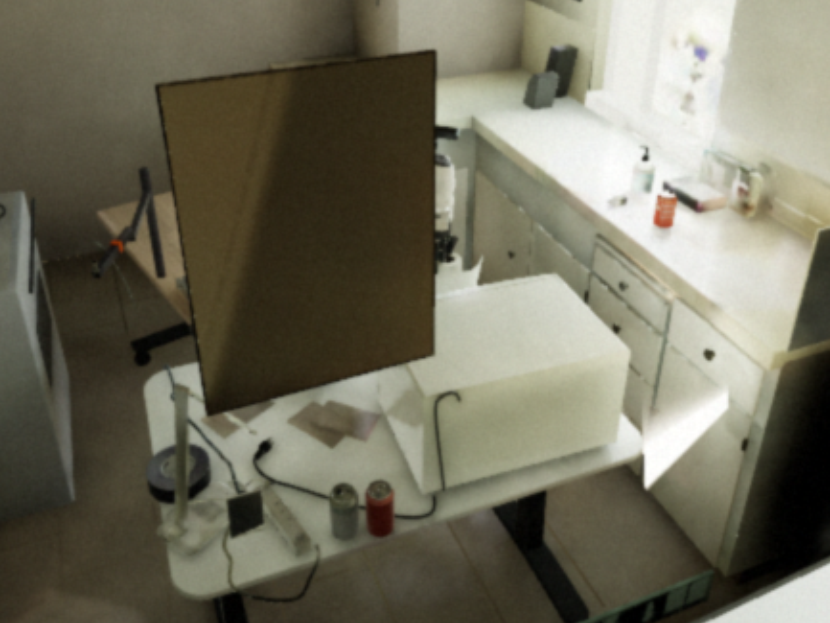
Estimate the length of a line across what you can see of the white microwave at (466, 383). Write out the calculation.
Physical span ≈ 64.5 cm
Endpoints: (381, 407), (622, 342)
Span in pixels = √((622 − 381)² + (407 − 342)²) = 250 px
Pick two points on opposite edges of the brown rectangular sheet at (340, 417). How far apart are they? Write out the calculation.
Physical span ≈ 15.6 cm
Endpoints: (320, 411), (373, 428)
Span in pixels = √((373 − 320)² + (428 − 411)²) = 56 px
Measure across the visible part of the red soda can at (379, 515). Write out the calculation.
Physical span ≈ 12.8 cm
Endpoints: (379, 479), (379, 536)
Span in pixels = 536 − 479 = 57 px
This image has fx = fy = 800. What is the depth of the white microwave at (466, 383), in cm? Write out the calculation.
Depth = focal length × physical span ÷ span in pixels = 800 × 64.5 ÷ 250 = 206.4 cm
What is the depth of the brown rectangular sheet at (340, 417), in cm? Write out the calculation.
Depth = focal length × physical span ÷ span in pixels = 800 × 15.6 ÷ 56 = 222.9 cm
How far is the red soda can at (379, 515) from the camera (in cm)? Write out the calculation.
Depth = focal length × physical span ÷ span in pixels = 800 × 12.8 ÷ 57 = 179.6 cm
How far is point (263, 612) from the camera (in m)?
2.475
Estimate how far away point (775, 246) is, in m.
2.576
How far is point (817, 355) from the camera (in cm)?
216.3
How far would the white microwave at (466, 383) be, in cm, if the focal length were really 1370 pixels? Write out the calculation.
Depth = focal length × physical span ÷ span in pixels = 1370 × 64.5 ÷ 250 = 353.5 cm
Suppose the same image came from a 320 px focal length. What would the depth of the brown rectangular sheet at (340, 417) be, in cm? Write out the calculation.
Depth = focal length × physical span ÷ span in pixels = 320 × 15.6 ÷ 56 = 89.1 cm
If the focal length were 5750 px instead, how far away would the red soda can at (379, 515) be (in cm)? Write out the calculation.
Depth = focal length × physical span ÷ span in pixels = 5750 × 12.8 ÷ 57 = 1291.2 cm
